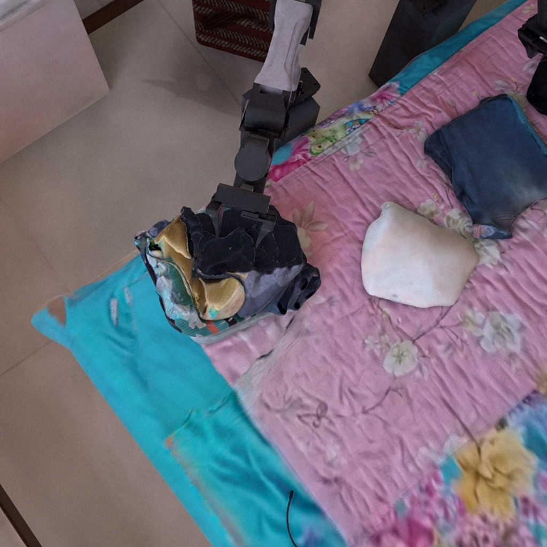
So how far away from us is the cream garment at (403, 271) in this picture? Answer: 1.53 metres
How far from the camera would you say the folded dark blue jeans at (506, 161) is? Answer: 1.60 metres
Is the surface at (49, 377) more in the foreground than the yellow garment at (216, 305)? Answer: no
Could you estimate how far the surface at (393, 435) is from the camera? Answer: 1.50 metres
Tell me how much more distant the surface at (325, 47) is than the surface at (124, 339). Answer: 0.74 metres
